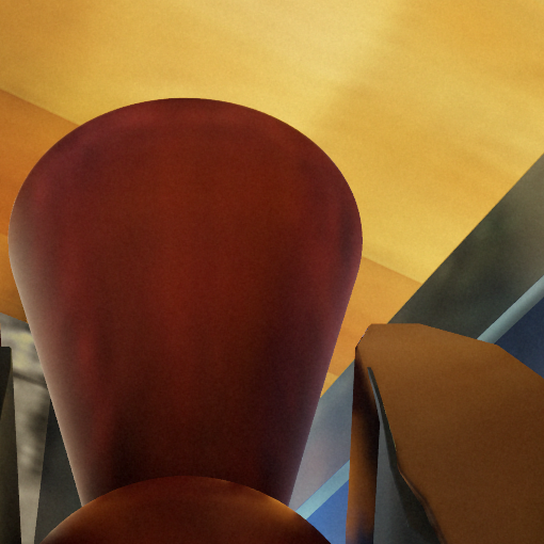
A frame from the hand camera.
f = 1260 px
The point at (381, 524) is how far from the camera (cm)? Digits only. 8
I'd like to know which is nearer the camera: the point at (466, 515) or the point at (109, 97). point at (466, 515)
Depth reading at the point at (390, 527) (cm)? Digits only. 8
